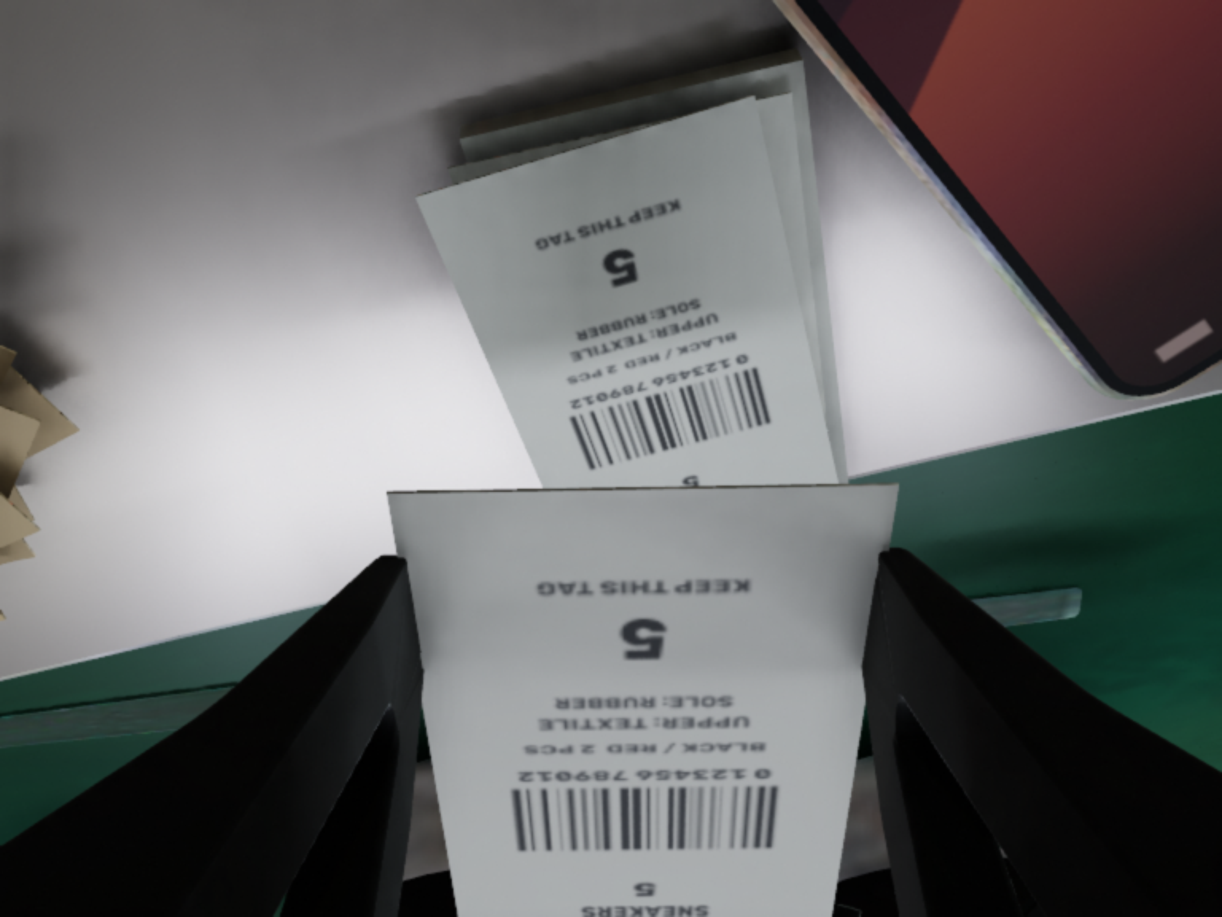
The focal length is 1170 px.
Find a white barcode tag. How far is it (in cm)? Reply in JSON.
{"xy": [602, 331], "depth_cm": 17.0}
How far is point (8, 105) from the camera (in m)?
0.15
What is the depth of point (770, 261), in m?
0.17
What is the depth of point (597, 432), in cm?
18.2
